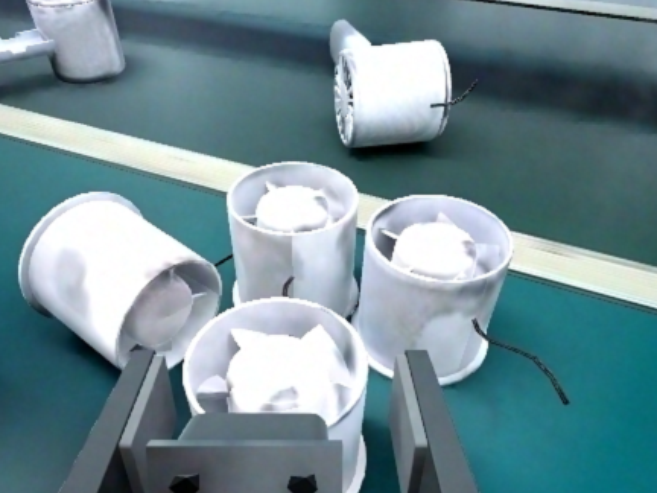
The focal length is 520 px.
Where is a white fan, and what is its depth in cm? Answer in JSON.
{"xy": [76, 52], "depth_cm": 38.6}
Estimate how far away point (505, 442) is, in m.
0.185
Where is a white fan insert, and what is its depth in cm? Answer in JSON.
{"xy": [133, 294], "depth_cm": 16.9}
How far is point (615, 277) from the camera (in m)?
0.244
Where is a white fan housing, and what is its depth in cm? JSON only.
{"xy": [397, 93], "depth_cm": 29.5}
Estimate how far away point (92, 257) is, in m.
0.178
